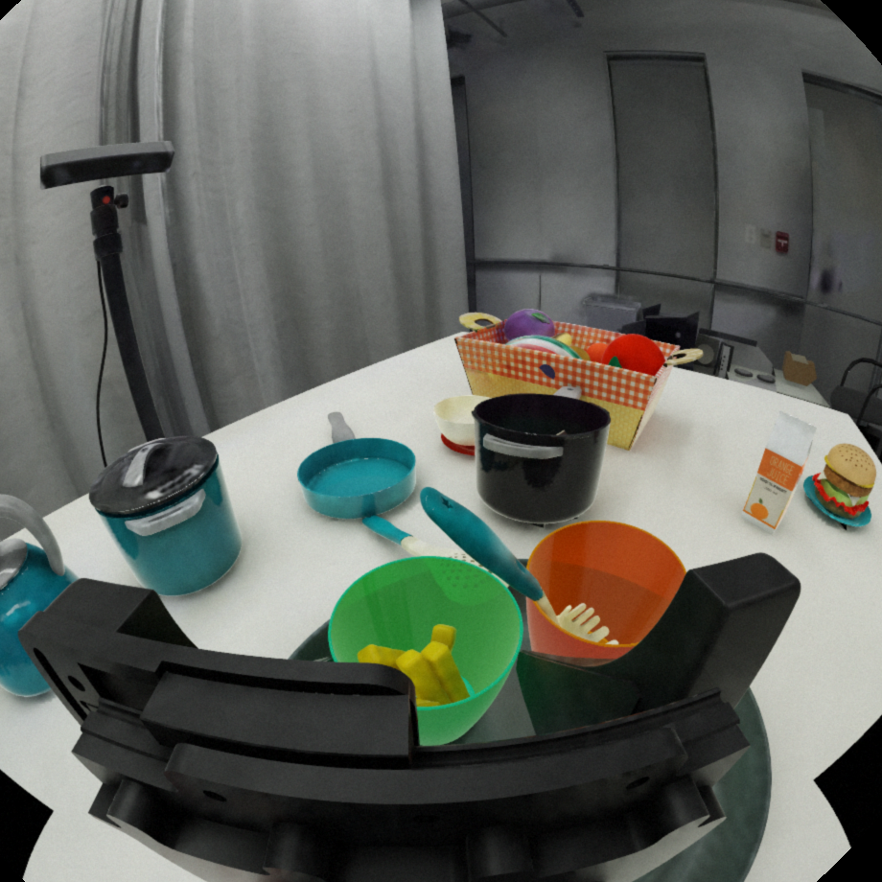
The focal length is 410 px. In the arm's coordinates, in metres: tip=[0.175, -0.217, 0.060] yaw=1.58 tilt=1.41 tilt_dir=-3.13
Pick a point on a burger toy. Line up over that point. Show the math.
Burger toy: at (850, 482)
Going straight down, the gripper lands at: (429, 703)
Gap right in the picture ≈ 0.430 m
Gap up in the picture ≈ 0.103 m
Picture right, in the arm's axes = (cos(yaw), sin(yaw)) = (cos(1.58), sin(1.58)) = (-0.009, 1.000)
Picture up, in the arm's axes = (-sin(yaw), cos(yaw)) = (-1.000, -0.009)
Move = gap right · picture right + gap up · picture up = 0.430 · (-0.009, 1.000) + 0.103 · (-1.000, -0.009) = (-0.107, 0.429) m
Goal = tip + move = (0.175, -0.217) + (-0.107, 0.429) = (0.068, 0.212) m
Distance to move = √((-0.107)² + 0.429²) = 0.442 m
Lined up already (within 0.02 m)? 0.442 ≥ 0.02, so no
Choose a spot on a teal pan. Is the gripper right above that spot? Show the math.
Teal pan: at (373, 475)
Going straight down, the gripper lands at: (429, 703)
Gap right in the picture ≈ -0.050 m
Gap up in the picture ≈ 0.260 m
Picture right, in the arm's axes = (cos(yaw), sin(yaw)) = (cos(1.58), sin(1.58)) = (-0.009, 1.000)
Picture up, in the arm's axes = (-sin(yaw), cos(yaw)) = (-1.000, -0.009)
Move = gap right · picture right + gap up · picture up = -0.050 · (-0.009, 1.000) + 0.260 · (-1.000, -0.009) = (-0.260, -0.052) m
Goal = tip + move = (0.175, -0.217) + (-0.260, -0.052) = (-0.085, -0.269) m
Distance to move = √((-0.260)² + (-0.052)²) = 0.265 m
Lined up (within 0.02 m)? 0.265 ≥ 0.02, so no
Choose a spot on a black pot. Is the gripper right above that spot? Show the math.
Black pot: at (532, 475)
Going straight down, the gripper lands at: (429, 703)
Gap right in the picture ≈ 0.081 m
Gap up in the picture ≈ 0.157 m
Picture right, in the arm's axes = (cos(yaw), sin(yaw)) = (cos(1.58), sin(1.58)) = (-0.009, 1.000)
Picture up, in the arm's axes = (-sin(yaw), cos(yaw)) = (-1.000, -0.009)
Move = gap right · picture right + gap up · picture up = 0.081 · (-0.009, 1.000) + 0.157 · (-1.000, -0.009) = (-0.158, 0.080) m
Goal = tip + move = (0.175, -0.217) + (-0.158, 0.080) = (0.017, -0.137) m
Distance to move = √((-0.158)² + 0.080²) = 0.177 m
Lined up (within 0.02 m)? 0.177 ≥ 0.02, so no
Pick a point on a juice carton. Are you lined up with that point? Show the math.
Juice carton: at (791, 442)
Going straight down, the gripper lands at: (429, 703)
Gap right in the picture ≈ 0.315 m
Gap up in the picture ≈ 0.125 m
Picture right, in the arm's axes = (cos(yaw), sin(yaw)) = (cos(1.58), sin(1.58)) = (-0.009, 1.000)
Picture up, in the arm's axes = (-sin(yaw), cos(yaw)) = (-1.000, -0.009)
Move = gap right · picture right + gap up · picture up = 0.315 · (-0.009, 1.000) + 0.125 · (-1.000, -0.009) = (-0.128, 0.314) m
Goal = tip + move = (0.175, -0.217) + (-0.128, 0.314) = (0.047, 0.097) m
Distance to move = √((-0.128)² + 0.314²) = 0.339 m
Lined up (within 0.02 m)? 0.339 ≥ 0.02, so no
